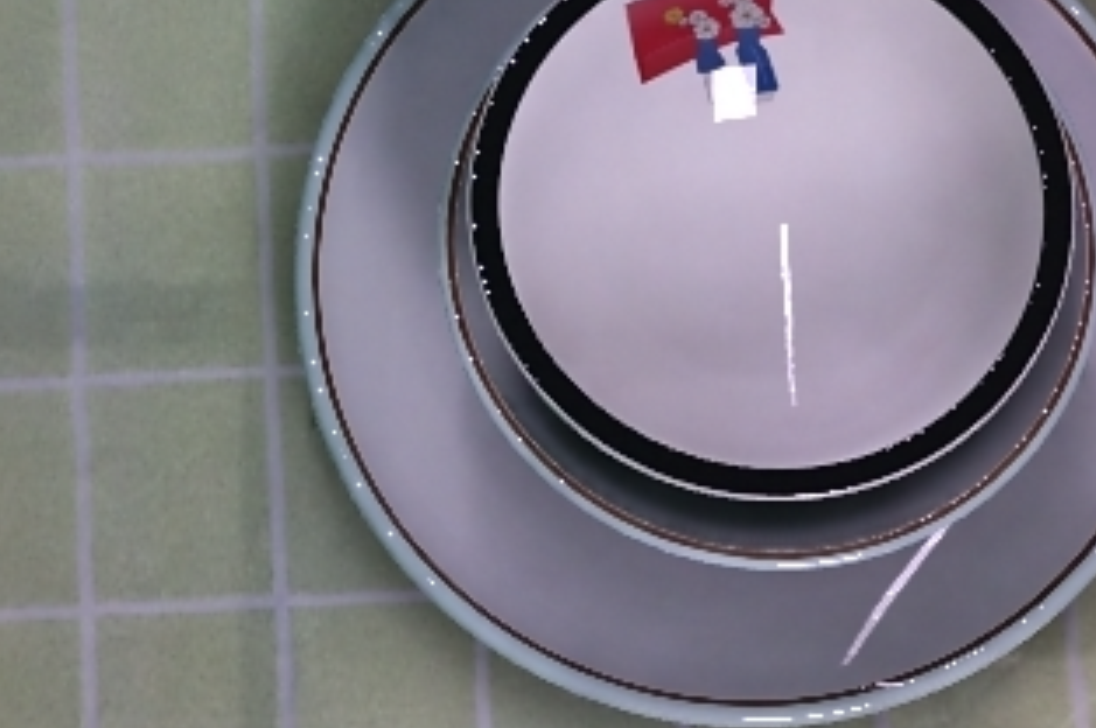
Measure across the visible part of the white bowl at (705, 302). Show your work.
Actual span ~ 11.4 cm
Edges: (465, 210), (1074, 210)
Apparent span = 1074 - 465 = 609 px
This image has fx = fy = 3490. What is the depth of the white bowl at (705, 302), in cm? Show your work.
Distance from the camera = focal length * actual span / apparent span = 3490 * 11.4 / 609 = 65.3 cm
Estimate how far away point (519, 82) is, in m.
0.66
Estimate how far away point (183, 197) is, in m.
0.72
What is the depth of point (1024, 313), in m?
0.65
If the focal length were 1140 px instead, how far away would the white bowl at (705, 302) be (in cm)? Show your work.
Distance from the camera = focal length * actual span / apparent span = 1140 * 11.4 / 609 = 21.3 cm
